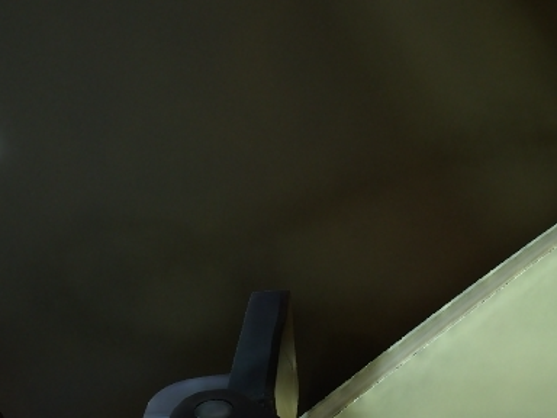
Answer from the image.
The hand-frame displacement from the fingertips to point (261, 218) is 50 millimeters left, 14 millimeters up and 12 millimeters forward.
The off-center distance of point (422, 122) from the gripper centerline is 17 millimeters left.
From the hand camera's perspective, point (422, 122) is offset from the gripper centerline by 31 millimeters up.
